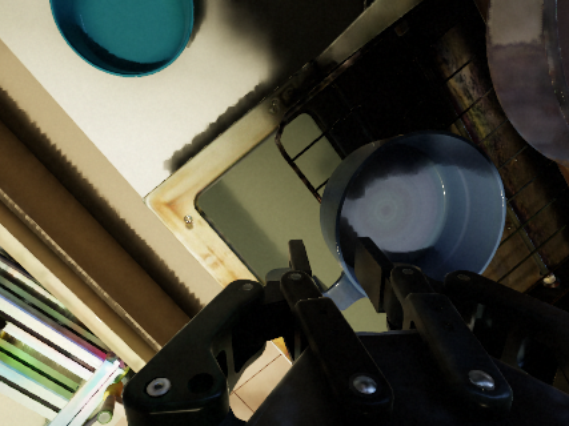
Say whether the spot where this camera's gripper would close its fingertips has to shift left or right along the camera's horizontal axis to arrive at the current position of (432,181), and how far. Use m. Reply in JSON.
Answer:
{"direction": "right", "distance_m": 0.084}

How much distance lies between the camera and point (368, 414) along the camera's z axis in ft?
0.219

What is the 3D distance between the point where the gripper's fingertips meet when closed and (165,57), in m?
0.266

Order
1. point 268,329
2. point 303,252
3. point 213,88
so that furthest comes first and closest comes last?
point 213,88 > point 303,252 > point 268,329

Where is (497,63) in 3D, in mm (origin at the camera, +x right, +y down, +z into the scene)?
(65, -46, 103)

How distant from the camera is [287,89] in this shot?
0.943 feet

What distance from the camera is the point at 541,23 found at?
82 millimetres

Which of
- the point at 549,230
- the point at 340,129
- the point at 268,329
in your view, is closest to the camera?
the point at 268,329

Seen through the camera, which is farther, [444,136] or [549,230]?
[549,230]

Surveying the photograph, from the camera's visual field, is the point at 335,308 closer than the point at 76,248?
Yes

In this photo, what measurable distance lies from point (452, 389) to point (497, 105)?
346 mm

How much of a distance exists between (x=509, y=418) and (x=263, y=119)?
259mm

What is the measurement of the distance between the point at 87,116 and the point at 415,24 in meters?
0.321

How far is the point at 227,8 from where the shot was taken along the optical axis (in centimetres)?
33.2

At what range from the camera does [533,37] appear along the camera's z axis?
0.086 metres

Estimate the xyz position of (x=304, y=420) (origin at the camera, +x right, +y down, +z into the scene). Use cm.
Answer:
(0.4, 4.4, 7.1)

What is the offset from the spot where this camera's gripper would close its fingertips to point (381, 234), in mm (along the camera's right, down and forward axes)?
(48, -6, 68)

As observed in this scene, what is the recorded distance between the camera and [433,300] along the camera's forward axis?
0.103 metres

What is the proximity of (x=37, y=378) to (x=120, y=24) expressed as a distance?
49.3cm

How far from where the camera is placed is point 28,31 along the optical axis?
300 millimetres

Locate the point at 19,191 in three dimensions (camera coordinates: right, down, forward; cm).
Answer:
(-34.3, -2.8, 41.5)

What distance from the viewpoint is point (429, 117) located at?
0.323m

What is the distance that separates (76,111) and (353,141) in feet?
0.890

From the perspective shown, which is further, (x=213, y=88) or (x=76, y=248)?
(x=76, y=248)

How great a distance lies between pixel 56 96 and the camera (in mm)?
314

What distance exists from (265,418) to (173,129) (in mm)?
320

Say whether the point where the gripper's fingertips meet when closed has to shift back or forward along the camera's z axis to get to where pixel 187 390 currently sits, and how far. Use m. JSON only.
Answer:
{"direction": "back", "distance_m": 0.099}
